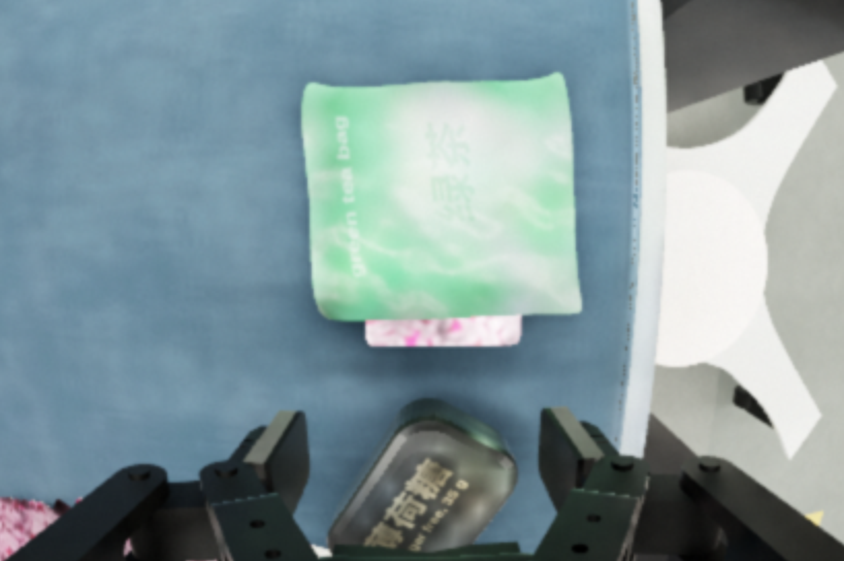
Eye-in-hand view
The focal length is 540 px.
- In the tool frame, what is the left/right and up/down move toward the green packet (metres)? Positive means right and up.
= (0.004, 0.076)
- you're the gripper. is the pink card @ [446, 333] less than 0.031 meters from your fingertips?
= Nope.
- What is the distance between the camera and the green packet (metres)?
= 0.186
- How far in front of the end effector tip, along its axis, is the spot at [58, 130] (metres)?
= 0.050
- What is the depth gap between the gripper fingertips and the spot at [607, 118], along the approach direction only (metres)?
= 0.050
- Should the hand be moved left or right to match up with the spot at [607, 118]?
= right
- Alignment to the spot at [58, 130], two components please: lateral and vertical. Measure in metres. Positive means right and up.
= (-0.155, 0.101)
